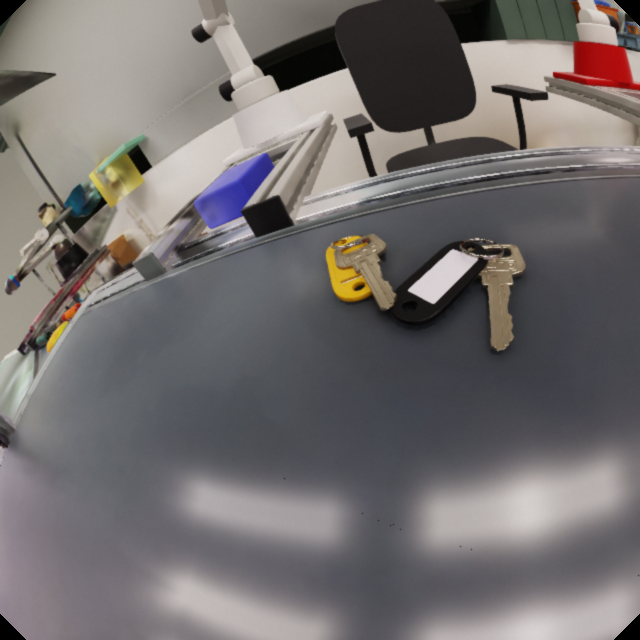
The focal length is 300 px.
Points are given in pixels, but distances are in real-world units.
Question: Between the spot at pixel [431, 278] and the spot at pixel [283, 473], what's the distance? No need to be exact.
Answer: 3 inches

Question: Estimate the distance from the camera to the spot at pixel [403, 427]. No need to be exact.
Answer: 3 inches

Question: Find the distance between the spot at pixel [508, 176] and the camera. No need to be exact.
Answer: 6 inches

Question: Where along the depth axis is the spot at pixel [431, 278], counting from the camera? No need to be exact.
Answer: 4 inches

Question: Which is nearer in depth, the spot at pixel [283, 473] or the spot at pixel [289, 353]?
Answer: The spot at pixel [283, 473]

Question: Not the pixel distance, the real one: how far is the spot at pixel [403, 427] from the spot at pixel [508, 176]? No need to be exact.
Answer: 7 inches

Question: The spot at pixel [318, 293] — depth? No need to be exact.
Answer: 5 inches

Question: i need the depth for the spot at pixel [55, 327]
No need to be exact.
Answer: 17 inches

